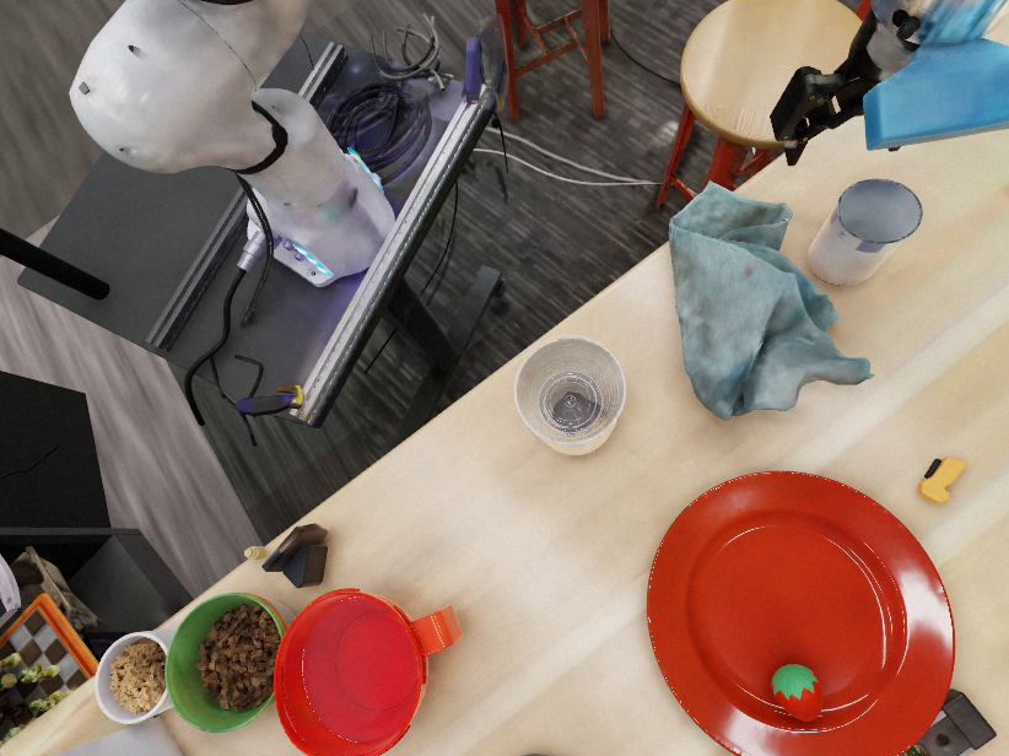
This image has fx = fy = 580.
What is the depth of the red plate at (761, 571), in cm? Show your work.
Actual size ~ 25.8 cm
Edges: (699, 726), (902, 524)
Size in pixels = sqrt((902 - 699)**2 + (726 - 524)**2) = 286 px
Distance from the camera = focal length * actual size / size in pixels = 580 * 25.8 / 286 = 52.3 cm
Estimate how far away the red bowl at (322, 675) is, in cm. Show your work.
Actual size ~ 14.1 cm
Edges: (288, 628), (420, 703)
Size in pixels = sqrt((420 - 288)**2 + (703 - 628)**2) = 152 px
Distance from the camera = focal length * actual size / size in pixels = 580 * 14.1 / 152 = 53.8 cm
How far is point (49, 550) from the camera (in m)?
1.503
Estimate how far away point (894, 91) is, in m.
0.380
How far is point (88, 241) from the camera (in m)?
0.907
